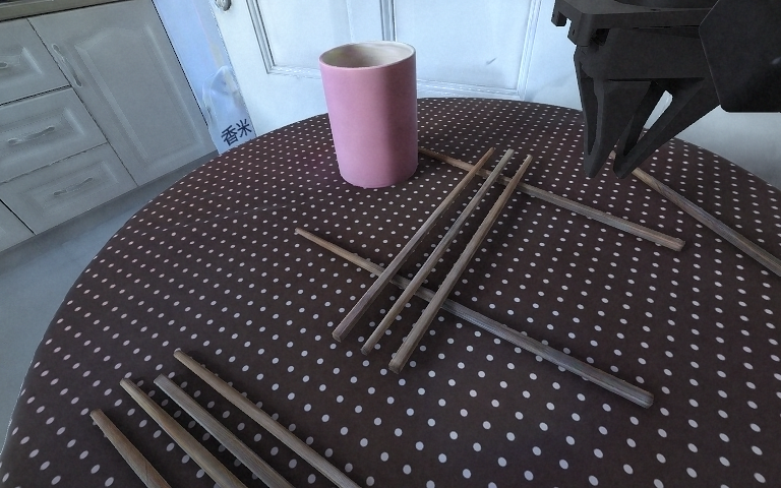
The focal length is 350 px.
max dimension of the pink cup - 136 mm
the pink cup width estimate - 79 mm
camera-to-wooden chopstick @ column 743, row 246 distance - 245 mm
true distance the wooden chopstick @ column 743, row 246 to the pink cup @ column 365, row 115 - 294 mm
